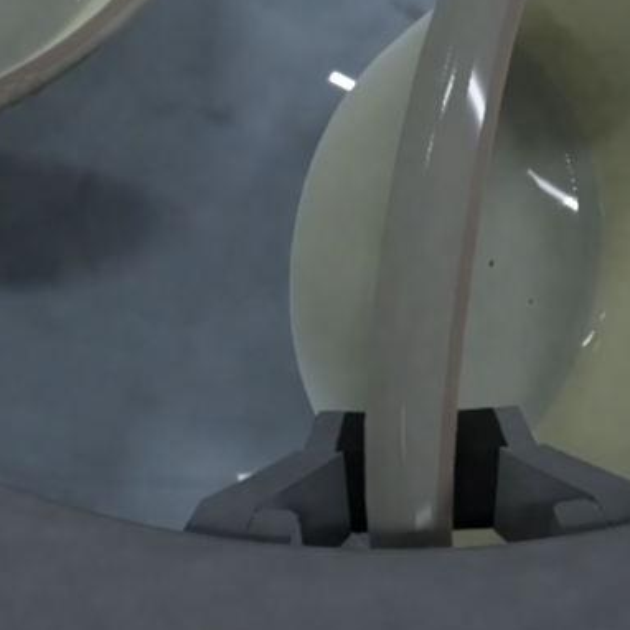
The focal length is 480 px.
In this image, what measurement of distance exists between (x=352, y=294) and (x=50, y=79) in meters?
0.209

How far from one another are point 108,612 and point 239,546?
15 millimetres

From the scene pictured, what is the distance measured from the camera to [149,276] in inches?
15.29

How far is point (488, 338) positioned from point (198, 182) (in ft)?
0.882

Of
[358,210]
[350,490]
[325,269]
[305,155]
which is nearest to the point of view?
[350,490]

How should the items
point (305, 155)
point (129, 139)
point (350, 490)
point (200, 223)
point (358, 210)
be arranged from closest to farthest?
1. point (350, 490)
2. point (358, 210)
3. point (129, 139)
4. point (200, 223)
5. point (305, 155)

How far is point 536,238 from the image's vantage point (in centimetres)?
27.4

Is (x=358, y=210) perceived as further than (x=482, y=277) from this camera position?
No

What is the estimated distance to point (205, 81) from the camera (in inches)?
14.62

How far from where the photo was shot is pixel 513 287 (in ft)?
0.884

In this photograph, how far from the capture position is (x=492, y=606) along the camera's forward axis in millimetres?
32

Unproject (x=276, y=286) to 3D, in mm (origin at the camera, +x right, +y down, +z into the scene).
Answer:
(-37, -27, 453)

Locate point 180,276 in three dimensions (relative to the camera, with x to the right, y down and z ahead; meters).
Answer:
(-0.116, -0.030, 0.403)

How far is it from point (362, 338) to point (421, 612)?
7.6 cm

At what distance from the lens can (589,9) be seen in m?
0.184

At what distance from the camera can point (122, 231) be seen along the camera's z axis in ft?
1.209

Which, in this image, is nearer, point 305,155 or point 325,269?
point 325,269

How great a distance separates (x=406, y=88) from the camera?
0.101m

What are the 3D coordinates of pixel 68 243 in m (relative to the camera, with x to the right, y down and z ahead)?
(-0.198, -0.048, 0.347)

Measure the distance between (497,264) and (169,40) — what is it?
0.317 meters

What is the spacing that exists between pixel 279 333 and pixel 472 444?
398 millimetres

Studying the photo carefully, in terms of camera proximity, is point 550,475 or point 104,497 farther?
point 104,497

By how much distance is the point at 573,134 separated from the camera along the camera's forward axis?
0.905ft
